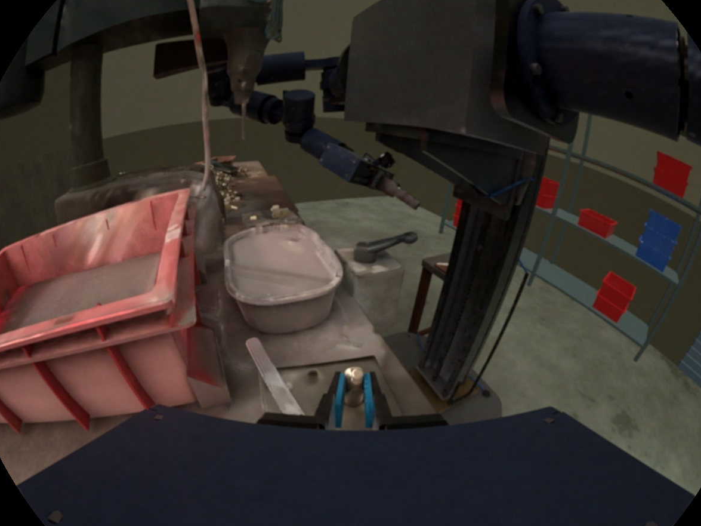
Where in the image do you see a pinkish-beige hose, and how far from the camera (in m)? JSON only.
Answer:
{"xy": [195, 24], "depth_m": 0.241}

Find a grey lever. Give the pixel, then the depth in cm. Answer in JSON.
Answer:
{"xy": [370, 252], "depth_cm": 39.1}

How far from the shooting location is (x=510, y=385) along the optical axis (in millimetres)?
1204

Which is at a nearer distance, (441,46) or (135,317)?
(135,317)

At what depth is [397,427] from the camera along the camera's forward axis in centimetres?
8.6

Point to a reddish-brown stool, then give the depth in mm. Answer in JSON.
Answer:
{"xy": [440, 265], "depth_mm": 981}

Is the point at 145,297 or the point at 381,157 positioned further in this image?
the point at 381,157

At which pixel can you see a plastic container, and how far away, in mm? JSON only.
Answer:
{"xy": [296, 261], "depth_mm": 351}

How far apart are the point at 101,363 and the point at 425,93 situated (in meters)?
0.388

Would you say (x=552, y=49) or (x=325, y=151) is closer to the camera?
(x=552, y=49)

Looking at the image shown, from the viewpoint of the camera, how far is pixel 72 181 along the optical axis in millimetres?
326

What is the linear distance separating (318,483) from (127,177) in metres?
0.615

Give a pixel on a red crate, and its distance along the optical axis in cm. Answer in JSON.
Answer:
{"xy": [107, 275], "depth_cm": 30.3}

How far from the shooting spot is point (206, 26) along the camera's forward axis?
31.2 centimetres

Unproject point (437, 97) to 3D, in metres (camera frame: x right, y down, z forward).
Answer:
(0.087, -0.168, 0.239)

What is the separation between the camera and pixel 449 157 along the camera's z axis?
0.324 metres

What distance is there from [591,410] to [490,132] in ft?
5.513

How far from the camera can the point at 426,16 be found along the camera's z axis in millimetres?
216

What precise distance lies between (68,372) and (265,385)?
0.173 meters

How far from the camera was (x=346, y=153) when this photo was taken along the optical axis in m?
0.436

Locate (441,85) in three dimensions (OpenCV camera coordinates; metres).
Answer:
(0.089, -0.178, 0.229)

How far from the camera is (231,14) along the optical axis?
28.6 cm
